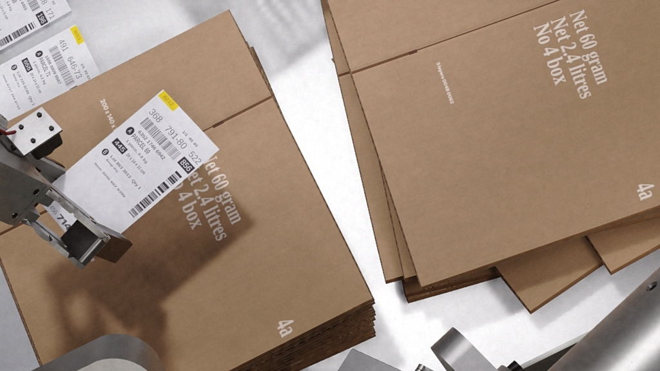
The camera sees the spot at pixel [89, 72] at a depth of 1.7 metres.
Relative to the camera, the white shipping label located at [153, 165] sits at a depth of 1.4 metres.
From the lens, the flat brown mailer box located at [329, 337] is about 1.5 metres away.
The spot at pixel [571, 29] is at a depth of 1.5 metres.
